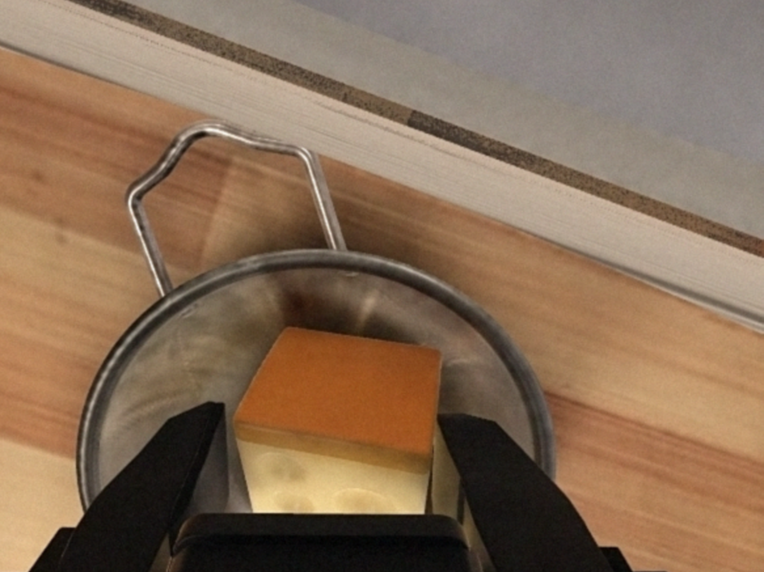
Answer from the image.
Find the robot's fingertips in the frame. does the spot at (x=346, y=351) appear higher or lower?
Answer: In the frame, the spot at (x=346, y=351) appears higher than the robot's fingertips.
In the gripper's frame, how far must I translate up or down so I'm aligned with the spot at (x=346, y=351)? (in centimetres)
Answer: The up/down move of the end effector in its own frame that lines it up with the spot at (x=346, y=351) is 2.0 centimetres up.
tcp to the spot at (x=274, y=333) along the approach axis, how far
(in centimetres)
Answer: Something like 2.1 centimetres.
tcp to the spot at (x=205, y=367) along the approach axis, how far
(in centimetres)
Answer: Something like 1.8 centimetres.
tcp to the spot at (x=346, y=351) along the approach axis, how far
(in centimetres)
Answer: Something like 0.9 centimetres.
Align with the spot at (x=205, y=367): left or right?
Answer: I'd say left.
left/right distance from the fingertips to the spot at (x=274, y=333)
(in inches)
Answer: Approximately 0.6 inches to the left.
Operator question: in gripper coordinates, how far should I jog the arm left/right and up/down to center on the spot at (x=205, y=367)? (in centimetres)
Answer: Go 3.1 centimetres to the left and 1.2 centimetres up.
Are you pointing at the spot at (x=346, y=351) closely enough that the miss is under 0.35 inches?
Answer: No.
